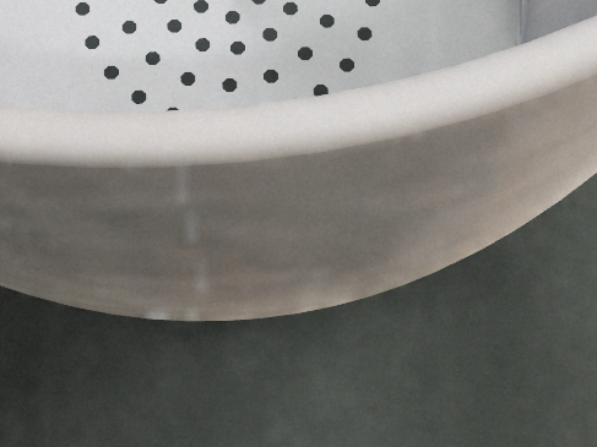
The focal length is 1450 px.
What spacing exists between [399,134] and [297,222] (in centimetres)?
1.9

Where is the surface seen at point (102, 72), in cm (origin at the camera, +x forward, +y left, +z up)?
(19.0, 2.6, 2.0)

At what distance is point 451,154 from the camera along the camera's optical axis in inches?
3.31

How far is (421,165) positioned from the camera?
0.278 feet

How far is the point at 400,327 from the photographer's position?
0.608ft

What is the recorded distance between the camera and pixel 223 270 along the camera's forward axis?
0.347 feet

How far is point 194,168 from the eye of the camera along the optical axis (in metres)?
0.076

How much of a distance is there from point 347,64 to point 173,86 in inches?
0.91

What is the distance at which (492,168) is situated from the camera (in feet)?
0.304

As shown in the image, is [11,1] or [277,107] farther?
[11,1]

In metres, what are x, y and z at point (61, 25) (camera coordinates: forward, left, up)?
(0.192, 0.031, 0.026)

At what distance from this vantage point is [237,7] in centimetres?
19.3

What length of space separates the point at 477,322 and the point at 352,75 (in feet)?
0.118

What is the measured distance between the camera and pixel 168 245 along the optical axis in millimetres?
97

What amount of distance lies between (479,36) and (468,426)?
5.1 cm

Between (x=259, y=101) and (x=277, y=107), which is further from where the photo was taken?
(x=259, y=101)

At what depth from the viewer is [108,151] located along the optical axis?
0.244 ft

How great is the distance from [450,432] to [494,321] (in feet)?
0.051

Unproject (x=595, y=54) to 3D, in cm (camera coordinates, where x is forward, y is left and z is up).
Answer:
(7.6, -1.6, 0.9)
